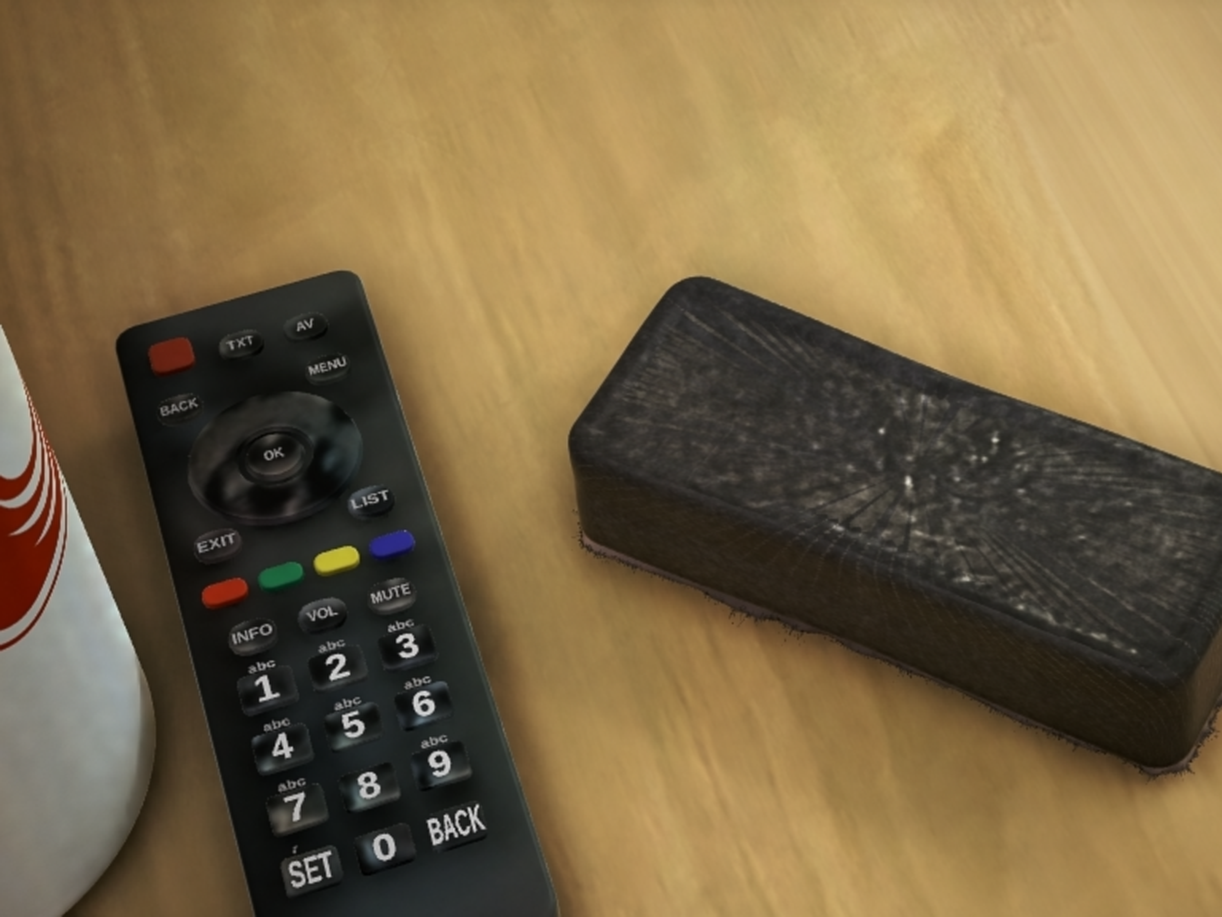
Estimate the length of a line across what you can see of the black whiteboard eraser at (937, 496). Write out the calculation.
Real size ~ 5.4 cm
Edges: (873, 657), (982, 386)
Apparent size = sqrt((982 - 873)**2 + (657 - 386)**2) = 292 px
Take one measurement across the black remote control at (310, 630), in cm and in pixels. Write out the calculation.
Real size ~ 4.9 cm
Edges: (192, 663), (459, 590)
Apparent size = sqrt((459 - 192)**2 + (663 - 590)**2) = 277 px
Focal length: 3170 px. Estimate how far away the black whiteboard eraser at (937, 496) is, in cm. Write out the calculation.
Depth = focal length * real size / apparent size = 3170 * 5.4 / 292 = 58.6 cm
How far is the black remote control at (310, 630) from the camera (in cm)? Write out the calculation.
Depth = focal length * real size / apparent size = 3170 * 4.9 / 277 = 56.1 cm
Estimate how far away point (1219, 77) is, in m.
0.670
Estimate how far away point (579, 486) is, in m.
0.589
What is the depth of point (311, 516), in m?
0.583
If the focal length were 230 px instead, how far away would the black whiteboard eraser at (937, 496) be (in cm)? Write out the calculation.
Depth = focal length * real size / apparent size = 230 * 5.4 / 292 = 4.3 cm
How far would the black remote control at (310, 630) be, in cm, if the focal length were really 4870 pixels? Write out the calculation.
Depth = focal length * real size / apparent size = 4870 * 4.9 / 277 = 86.1 cm
